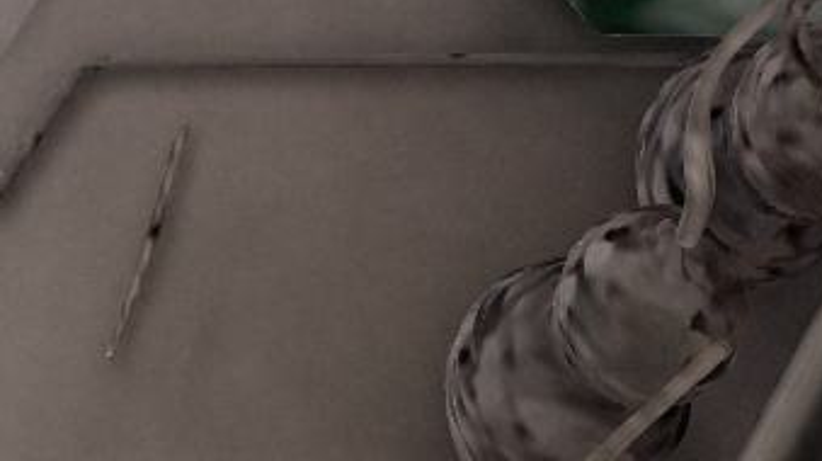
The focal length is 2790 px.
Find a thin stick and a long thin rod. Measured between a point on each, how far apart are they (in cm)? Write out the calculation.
Thin stick: at (183, 137), depth: about 82.8 cm
Long thin rod: at (289, 59), depth: about 83.8 cm
Offset across the image: about 3.8 cm
Depth offset = 83.8 - 82.8 = 1.0 cm
Distance = sqrt(offset across the image^2 + depth offset^2) = sqrt(3.8^2 + 1.0^2) = 3.9 cm
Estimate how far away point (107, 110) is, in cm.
83.2
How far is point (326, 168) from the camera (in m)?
0.832
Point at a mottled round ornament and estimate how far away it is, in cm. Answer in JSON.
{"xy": [709, 360], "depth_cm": 61.8}
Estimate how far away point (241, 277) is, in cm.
81.9
